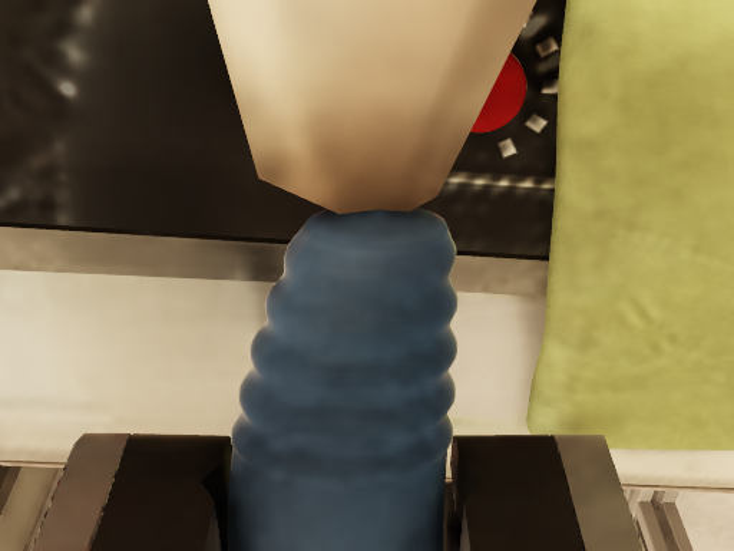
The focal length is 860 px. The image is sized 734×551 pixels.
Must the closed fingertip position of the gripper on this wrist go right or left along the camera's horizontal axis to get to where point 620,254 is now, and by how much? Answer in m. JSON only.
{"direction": "right", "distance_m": 0.038}

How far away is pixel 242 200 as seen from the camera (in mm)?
124

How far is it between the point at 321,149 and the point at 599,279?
7.3cm

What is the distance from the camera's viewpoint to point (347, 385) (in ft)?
0.22

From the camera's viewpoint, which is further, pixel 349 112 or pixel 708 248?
pixel 708 248

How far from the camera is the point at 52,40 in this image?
11.1cm

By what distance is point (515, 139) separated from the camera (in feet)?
0.39

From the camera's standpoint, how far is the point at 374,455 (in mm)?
71

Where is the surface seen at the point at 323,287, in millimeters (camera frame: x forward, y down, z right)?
(64, 1, -3)

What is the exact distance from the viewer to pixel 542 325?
0.14 m

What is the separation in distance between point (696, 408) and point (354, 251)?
0.333 feet

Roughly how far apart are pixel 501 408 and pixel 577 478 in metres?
0.07

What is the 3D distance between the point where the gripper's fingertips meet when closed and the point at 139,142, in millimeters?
56

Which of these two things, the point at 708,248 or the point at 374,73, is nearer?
the point at 374,73

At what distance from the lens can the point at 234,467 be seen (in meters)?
0.08

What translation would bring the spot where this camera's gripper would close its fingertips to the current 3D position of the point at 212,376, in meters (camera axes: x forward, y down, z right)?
(0.056, -0.003, -0.024)

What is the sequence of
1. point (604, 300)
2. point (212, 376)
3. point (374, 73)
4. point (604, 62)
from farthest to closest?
point (212, 376)
point (604, 300)
point (604, 62)
point (374, 73)

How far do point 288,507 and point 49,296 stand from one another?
0.08 metres

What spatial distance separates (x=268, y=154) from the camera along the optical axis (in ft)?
0.21

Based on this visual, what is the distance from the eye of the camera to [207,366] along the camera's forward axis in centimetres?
14.6

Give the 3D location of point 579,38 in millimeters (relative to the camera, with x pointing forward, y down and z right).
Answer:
(107, -29, 26)

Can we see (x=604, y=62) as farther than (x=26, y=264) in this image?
No

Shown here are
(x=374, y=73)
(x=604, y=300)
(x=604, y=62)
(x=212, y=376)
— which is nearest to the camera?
(x=374, y=73)

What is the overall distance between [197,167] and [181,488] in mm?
56

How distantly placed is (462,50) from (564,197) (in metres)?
0.06

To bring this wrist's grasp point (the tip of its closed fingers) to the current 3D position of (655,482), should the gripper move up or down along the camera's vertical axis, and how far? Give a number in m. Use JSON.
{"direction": "down", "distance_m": 0.019}

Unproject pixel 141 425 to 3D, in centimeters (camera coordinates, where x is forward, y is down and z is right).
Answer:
(15.3, 2.7, -4.0)
